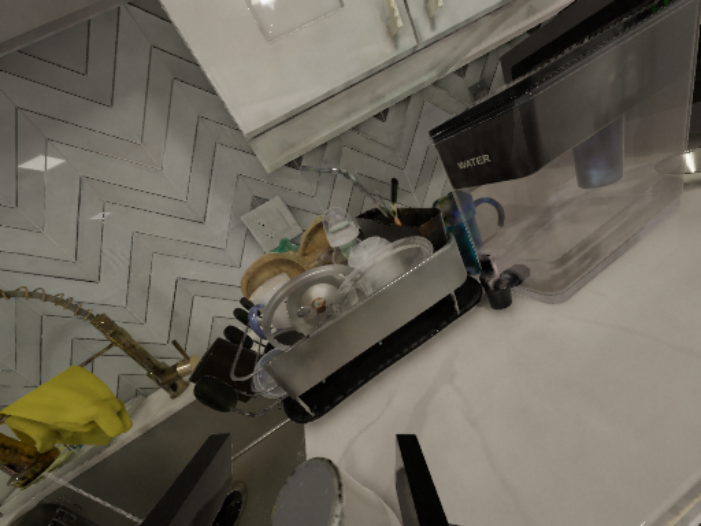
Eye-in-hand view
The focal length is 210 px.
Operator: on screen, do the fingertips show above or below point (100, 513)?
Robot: above
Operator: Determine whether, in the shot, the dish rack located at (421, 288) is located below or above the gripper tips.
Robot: above
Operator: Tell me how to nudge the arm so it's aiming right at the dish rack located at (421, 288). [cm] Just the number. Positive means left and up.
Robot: [-10.4, +2.9]
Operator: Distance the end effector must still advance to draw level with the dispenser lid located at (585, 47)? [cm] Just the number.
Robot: 11.4
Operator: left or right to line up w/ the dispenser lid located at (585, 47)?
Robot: right
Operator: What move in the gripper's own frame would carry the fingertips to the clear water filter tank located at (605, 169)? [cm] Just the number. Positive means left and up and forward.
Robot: [-29.4, +16.7, +15.8]
